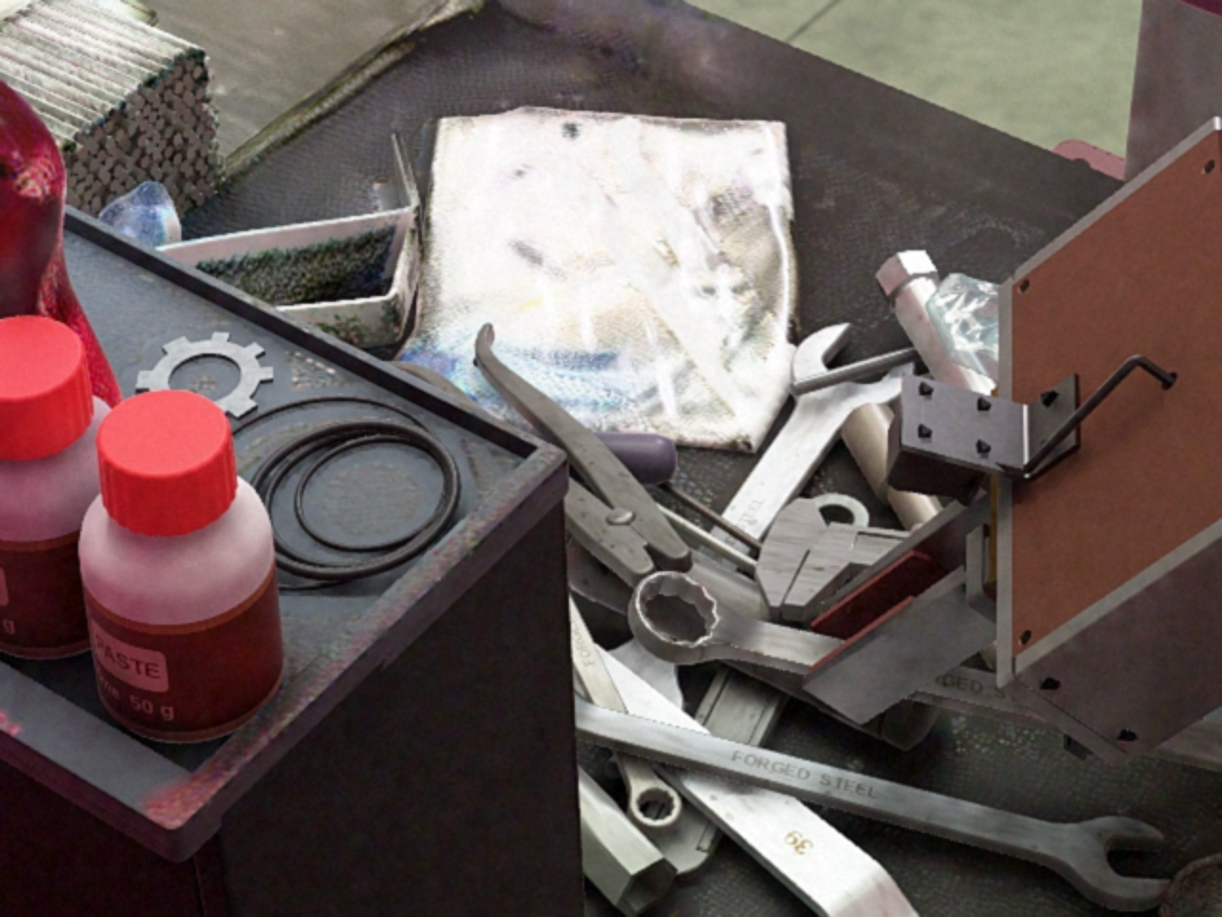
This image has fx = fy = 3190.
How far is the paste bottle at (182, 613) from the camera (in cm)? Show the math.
True size ≈ 3.9 cm
Opposite edges: (88, 625), (278, 601)
Size in pixels = √((278 - 88)² + (625 - 601)²) = 192 px
Distance = focal length × true size / size in pixels = 3190 × 3.9 / 192 = 64.8 cm
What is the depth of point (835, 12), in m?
2.508
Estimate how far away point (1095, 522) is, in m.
0.789
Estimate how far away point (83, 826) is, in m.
0.693
